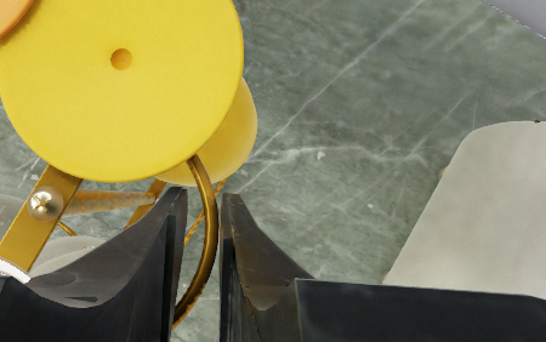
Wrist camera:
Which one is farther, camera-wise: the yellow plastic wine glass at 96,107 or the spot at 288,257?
the yellow plastic wine glass at 96,107

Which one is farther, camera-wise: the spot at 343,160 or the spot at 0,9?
the spot at 343,160

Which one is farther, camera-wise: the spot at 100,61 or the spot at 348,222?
the spot at 348,222

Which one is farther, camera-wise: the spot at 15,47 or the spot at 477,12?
the spot at 477,12

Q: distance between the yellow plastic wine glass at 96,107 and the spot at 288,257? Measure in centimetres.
approximately 7.6 centimetres

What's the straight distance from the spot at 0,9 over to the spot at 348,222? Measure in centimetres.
approximately 43.5 centimetres

